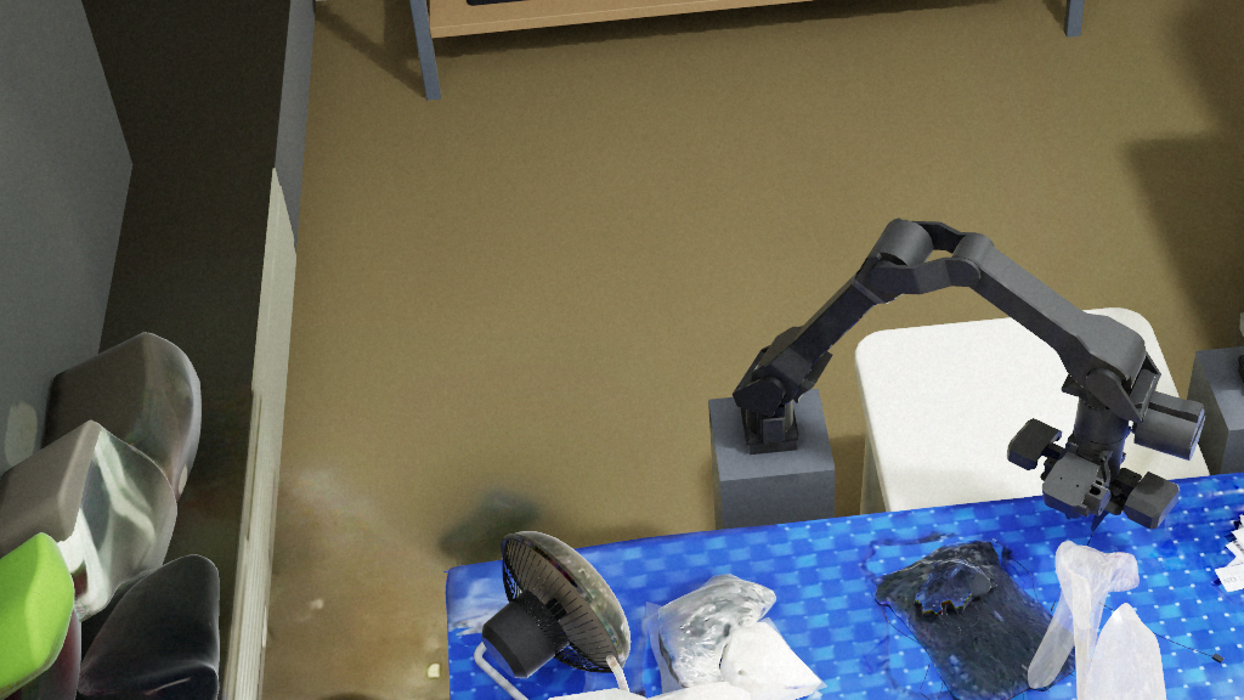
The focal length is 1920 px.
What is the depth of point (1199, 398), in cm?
243.9
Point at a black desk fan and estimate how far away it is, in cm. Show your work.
Pixel: (515, 638)
Opposite edges: (494, 615), (624, 615)
Apparent size = 624 - 494 = 130 px
True size: about 14.2 cm
Depth = focal length * true size / apparent size = 1920 * 14.2 / 130 = 209.7 cm
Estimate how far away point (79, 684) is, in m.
2.39
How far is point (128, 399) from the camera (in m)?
2.51
